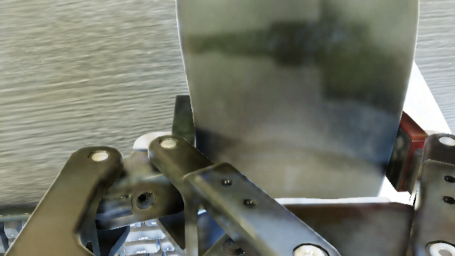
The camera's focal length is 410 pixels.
Query: Check whether the spot at <36, 81> sits less than 21 cm away from the jaw tips. Yes or no?
Result: no
Query: Quick sanity check: is the spot at <75, 120> closer than 70 cm to the end effector tips? Yes or no?
Result: yes
Query: Looking at the image, is the spot at <35, 116> situated on the gripper's left or right?
Result: left
Query: in my own camera frame should I move up or down so I'm pointing straight at the spot at <35, 116>
Result: down
Query: What is the remaining forward travel for the fingers to reach the spot at <35, 116>? Roughly is fine.
Result: about 24 cm
